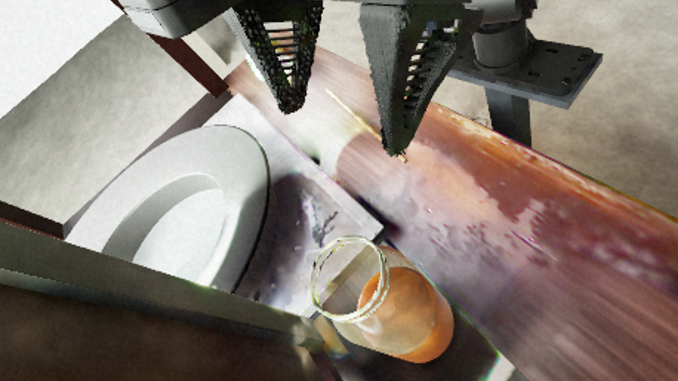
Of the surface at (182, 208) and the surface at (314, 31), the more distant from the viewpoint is the surface at (182, 208).
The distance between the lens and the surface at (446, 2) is 5.2 in.
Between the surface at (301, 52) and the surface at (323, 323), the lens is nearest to the surface at (301, 52).
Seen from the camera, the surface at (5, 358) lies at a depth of 5.8 in.
